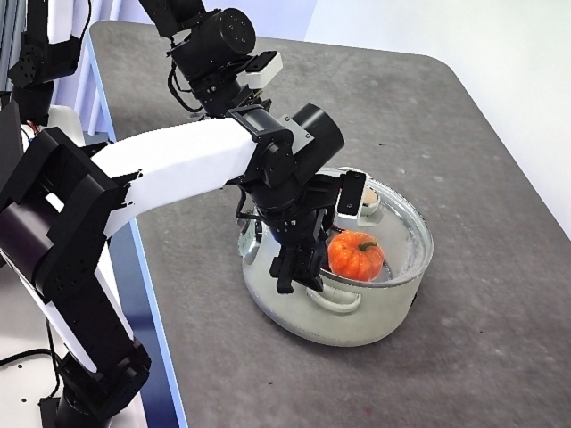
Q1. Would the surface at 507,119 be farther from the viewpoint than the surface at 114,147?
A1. Yes

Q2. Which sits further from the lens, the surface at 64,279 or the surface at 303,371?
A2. The surface at 303,371

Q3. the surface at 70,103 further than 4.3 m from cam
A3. No

